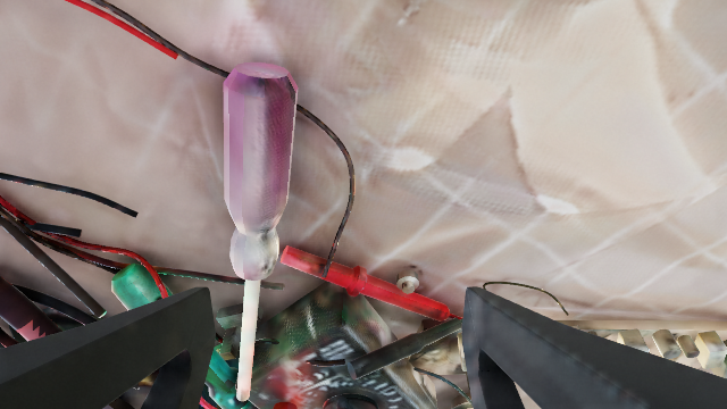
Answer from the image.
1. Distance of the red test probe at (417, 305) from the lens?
Looks like 0.226 m.
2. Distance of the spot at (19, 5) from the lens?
Looks like 0.144 m.
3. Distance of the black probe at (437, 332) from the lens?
Looks like 0.225 m.
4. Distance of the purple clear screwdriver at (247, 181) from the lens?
Looks like 0.156 m.
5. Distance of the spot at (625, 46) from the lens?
Looks like 0.153 m.
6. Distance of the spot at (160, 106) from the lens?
Looks like 0.167 m.
